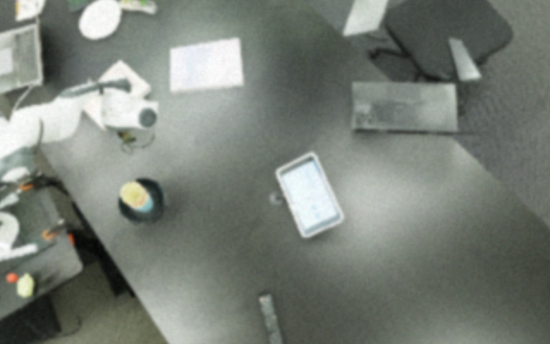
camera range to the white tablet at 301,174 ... 1.79 m
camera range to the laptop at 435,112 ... 1.89 m
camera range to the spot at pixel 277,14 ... 2.09 m
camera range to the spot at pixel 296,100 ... 1.96 m
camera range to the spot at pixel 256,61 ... 2.03 m
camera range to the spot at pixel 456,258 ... 1.73 m
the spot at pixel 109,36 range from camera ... 2.11 m
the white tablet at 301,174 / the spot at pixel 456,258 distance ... 0.58 m
